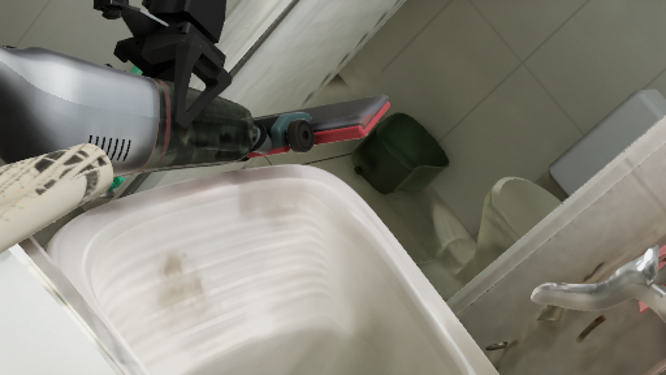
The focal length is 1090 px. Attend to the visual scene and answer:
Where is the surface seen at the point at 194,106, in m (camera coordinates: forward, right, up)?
(1.057, -0.135, 0.079)

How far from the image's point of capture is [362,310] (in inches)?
56.09

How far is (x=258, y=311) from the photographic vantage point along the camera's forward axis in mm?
1274

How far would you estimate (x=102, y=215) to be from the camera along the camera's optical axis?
3.462 feet

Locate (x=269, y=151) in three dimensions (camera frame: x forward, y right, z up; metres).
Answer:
(1.223, -0.071, 0.040)

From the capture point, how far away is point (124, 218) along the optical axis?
1.08 metres

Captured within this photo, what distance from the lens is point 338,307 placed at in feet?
4.67

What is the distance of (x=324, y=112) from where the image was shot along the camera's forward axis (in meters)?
1.27

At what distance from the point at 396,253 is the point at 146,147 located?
1.626 ft

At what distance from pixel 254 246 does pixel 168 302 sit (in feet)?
0.58

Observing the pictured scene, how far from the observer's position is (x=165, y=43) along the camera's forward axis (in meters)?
1.07

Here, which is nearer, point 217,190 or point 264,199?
point 217,190

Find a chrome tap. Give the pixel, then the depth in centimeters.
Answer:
(643, 288), 99.6 centimeters

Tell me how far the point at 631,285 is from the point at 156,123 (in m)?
0.47

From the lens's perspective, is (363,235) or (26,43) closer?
(363,235)

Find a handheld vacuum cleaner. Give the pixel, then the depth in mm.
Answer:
[236, 133], 1131 mm

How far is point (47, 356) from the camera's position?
723mm

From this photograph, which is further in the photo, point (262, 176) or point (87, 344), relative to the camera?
point (262, 176)

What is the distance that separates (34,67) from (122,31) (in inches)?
42.97
